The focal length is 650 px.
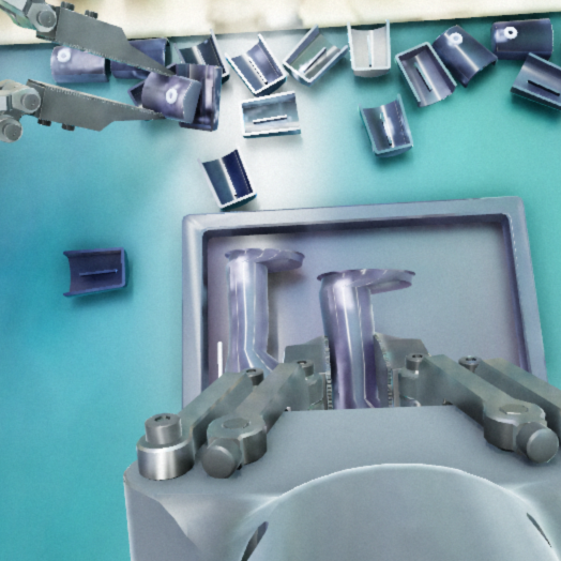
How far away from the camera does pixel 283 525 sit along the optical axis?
89mm

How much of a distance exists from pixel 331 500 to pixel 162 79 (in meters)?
0.247

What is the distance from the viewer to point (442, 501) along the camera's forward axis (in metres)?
0.082

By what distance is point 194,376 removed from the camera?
281 millimetres

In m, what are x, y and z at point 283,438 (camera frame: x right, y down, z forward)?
(0.001, 0.031, 0.131)

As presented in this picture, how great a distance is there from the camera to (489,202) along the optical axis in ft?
0.945

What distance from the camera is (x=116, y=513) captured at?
28.3 cm

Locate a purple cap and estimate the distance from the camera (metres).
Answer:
[184, 90], 0.285 metres

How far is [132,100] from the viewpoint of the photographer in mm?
319

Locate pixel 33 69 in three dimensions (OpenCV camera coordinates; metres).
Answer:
(-0.127, -0.109, 0.339)

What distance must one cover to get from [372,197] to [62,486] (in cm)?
18.7

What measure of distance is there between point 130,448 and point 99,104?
0.481 ft

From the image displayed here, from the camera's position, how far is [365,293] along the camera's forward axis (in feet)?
0.719

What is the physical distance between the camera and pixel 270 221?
29.5 centimetres

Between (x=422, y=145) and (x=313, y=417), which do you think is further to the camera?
(x=422, y=145)

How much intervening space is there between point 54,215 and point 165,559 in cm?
23.7

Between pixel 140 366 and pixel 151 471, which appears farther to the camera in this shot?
pixel 140 366
